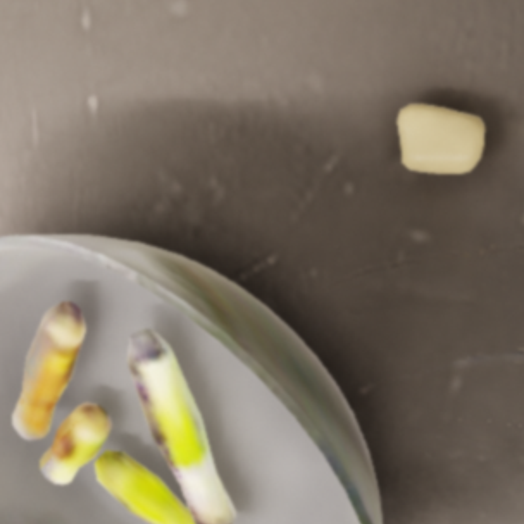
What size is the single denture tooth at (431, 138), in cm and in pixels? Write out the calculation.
True span ~ 1.1 cm
Edge pixels: (399, 138), (484, 138)
Apparent span = 484 - 399 = 85 px
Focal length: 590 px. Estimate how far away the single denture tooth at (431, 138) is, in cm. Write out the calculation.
Depth = focal length * true span / apparent span = 590 * 1.1 / 85 = 7.6 cm
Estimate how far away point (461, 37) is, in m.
0.07
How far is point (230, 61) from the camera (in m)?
0.08
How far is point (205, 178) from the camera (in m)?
0.09
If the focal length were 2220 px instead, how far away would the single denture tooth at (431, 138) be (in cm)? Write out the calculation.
Depth = focal length * true span / apparent span = 2220 * 1.1 / 85 = 28.7 cm
